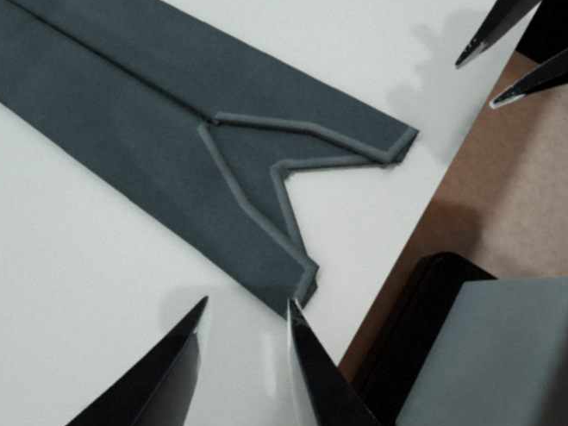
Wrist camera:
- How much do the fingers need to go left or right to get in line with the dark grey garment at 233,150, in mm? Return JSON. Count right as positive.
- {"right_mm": -22}
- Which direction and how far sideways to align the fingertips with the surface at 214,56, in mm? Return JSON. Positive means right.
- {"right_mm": -43}
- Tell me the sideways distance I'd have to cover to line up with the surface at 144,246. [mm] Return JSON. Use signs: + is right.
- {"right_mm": -85}
